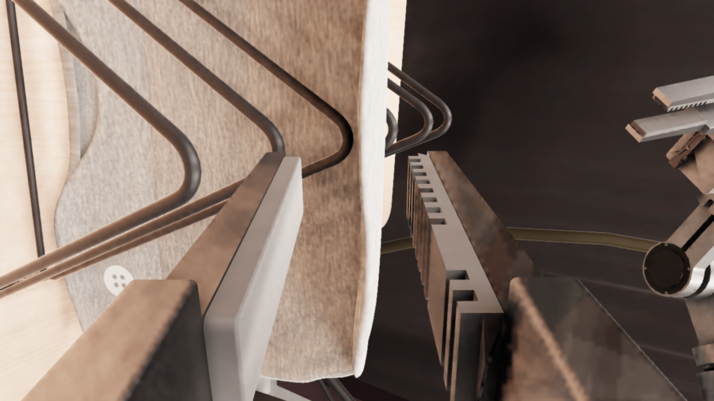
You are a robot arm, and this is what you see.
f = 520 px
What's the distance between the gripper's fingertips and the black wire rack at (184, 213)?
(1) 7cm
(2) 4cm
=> 1
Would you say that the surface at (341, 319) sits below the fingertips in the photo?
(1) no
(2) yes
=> 2
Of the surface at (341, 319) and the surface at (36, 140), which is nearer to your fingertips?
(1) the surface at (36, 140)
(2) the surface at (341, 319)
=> 2
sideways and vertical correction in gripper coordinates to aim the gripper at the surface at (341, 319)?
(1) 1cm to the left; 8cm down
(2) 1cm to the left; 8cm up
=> 1
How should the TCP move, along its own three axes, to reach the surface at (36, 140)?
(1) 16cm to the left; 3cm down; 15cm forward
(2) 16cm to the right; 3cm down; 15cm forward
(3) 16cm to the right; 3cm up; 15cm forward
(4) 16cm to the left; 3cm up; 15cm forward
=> 1
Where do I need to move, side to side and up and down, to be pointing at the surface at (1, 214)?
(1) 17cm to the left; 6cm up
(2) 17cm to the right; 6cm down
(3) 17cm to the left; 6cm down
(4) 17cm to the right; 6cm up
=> 3
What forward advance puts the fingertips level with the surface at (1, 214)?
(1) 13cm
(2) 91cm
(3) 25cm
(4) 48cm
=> 1
